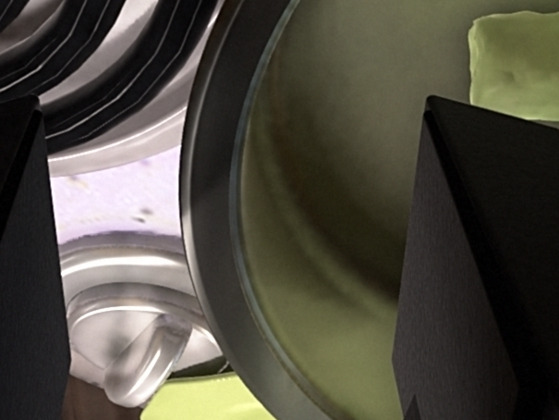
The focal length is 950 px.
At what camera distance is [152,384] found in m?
0.181

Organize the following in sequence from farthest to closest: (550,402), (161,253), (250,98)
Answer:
(161,253) → (250,98) → (550,402)

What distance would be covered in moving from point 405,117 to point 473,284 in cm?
5.8

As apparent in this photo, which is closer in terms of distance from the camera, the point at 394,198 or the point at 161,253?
the point at 394,198

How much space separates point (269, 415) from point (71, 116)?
0.101 meters

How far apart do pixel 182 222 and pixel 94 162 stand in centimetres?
5.6

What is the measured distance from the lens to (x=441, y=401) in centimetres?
7.0

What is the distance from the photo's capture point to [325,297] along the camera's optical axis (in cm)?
12.1

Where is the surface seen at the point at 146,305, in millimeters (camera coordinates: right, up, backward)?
(-25, -18, -178)

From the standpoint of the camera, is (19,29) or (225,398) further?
(225,398)

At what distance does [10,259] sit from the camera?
0.063 meters

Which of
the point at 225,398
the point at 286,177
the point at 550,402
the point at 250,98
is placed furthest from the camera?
the point at 225,398

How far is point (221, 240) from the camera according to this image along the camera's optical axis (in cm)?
9.2

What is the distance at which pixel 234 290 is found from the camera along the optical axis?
3.75 inches

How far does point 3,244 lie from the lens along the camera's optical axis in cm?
6.1

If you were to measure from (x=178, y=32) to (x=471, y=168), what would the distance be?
51 millimetres

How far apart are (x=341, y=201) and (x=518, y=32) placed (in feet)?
0.126

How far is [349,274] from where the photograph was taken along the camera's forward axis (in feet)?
0.419

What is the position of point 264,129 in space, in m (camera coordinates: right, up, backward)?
(-0.002, 0.010, -0.115)

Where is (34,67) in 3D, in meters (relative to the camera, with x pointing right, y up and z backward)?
(-0.030, 0.018, -0.116)

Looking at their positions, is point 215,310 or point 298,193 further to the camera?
point 298,193

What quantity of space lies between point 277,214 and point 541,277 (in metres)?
0.063

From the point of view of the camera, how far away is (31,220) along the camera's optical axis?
7.0cm
